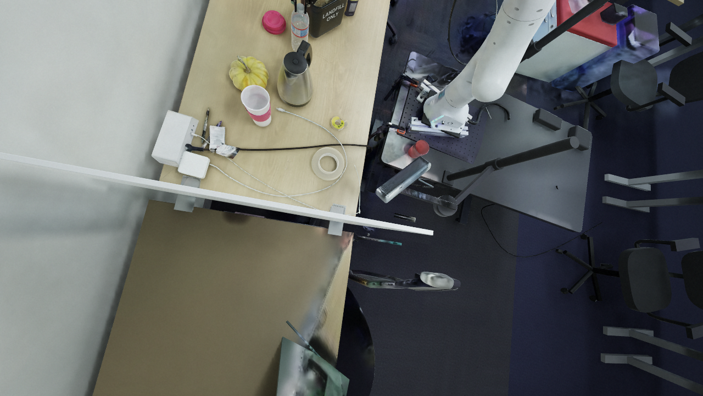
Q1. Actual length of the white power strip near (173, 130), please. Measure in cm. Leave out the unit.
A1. 18.7

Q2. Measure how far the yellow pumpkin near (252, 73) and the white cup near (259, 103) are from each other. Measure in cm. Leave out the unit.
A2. 12.2

